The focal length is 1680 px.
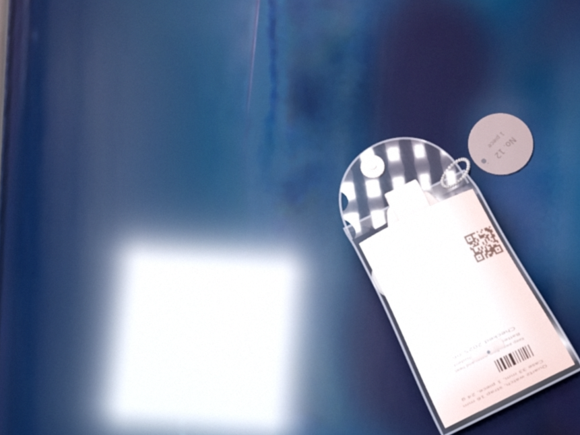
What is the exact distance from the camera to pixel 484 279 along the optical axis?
2.456 ft

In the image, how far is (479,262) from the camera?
751 mm

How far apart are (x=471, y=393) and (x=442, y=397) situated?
0.49 inches

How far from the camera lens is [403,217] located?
2.498 ft

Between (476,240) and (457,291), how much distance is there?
0.084 feet

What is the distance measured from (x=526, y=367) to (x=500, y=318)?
24 mm

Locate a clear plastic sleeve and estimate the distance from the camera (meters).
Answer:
(448,254), 0.752 meters

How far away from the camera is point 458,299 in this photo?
2.449ft

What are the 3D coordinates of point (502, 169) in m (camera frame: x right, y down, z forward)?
(0.099, -0.022, 0.776)

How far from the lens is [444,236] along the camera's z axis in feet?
2.48

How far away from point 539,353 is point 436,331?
0.151ft

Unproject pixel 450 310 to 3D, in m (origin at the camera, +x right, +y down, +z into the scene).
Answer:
(0.071, 0.042, 0.746)

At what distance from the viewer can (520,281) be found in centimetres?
75.1

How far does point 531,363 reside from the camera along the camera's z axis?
29.13 inches

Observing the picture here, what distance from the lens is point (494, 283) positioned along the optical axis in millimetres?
748
